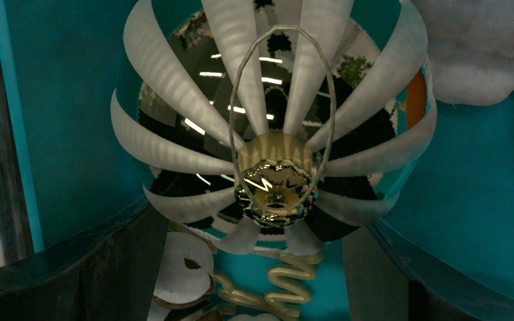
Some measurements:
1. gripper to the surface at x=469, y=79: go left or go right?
right
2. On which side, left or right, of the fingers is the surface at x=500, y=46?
right
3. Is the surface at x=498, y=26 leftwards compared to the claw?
no
